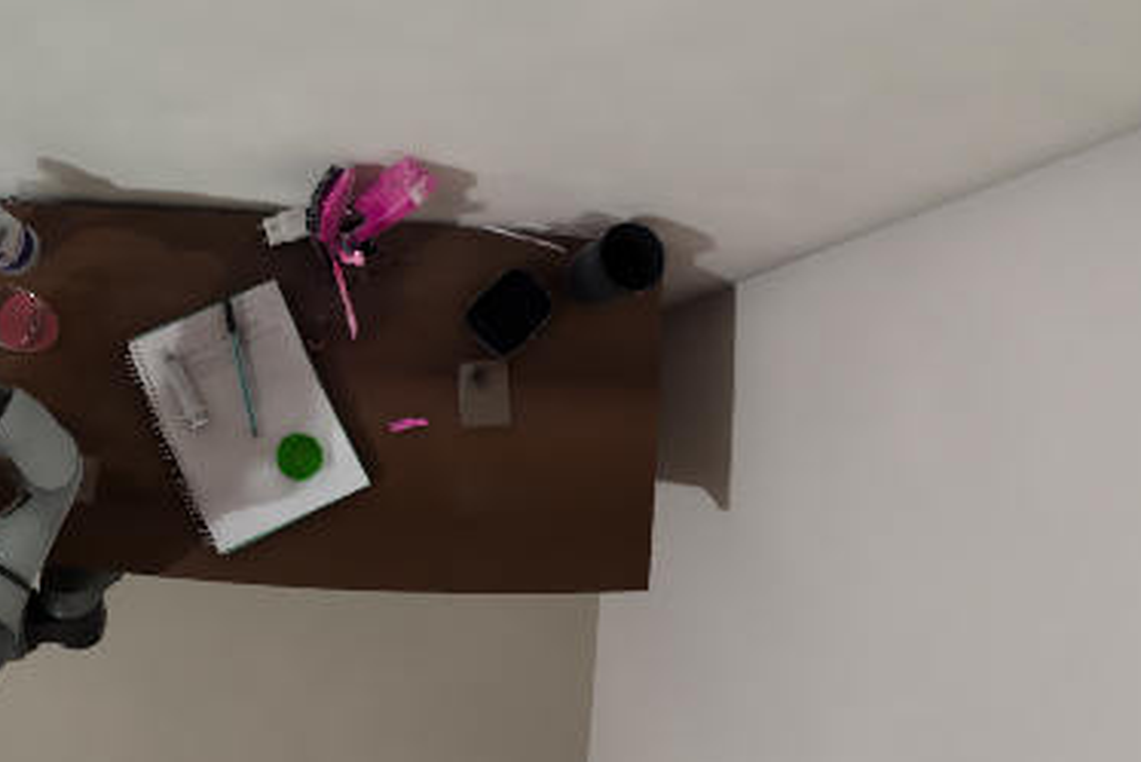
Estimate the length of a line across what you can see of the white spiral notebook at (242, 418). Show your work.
Real size ≈ 28.2 cm
Edge pixels: (194, 312), (291, 523)
Apparent size = √((291 − 194)² + (523 − 312)²) = 232 px
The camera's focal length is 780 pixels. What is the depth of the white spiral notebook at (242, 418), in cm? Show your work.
Distance = focal length × real size ÷ apparent size = 780 × 28.2 ÷ 232 = 94.8 cm
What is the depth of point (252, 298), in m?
0.909
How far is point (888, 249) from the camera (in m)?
0.910
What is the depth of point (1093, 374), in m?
0.592
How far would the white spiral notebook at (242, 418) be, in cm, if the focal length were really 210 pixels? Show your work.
Distance = focal length × real size ÷ apparent size = 210 × 28.2 ÷ 232 = 25.5 cm
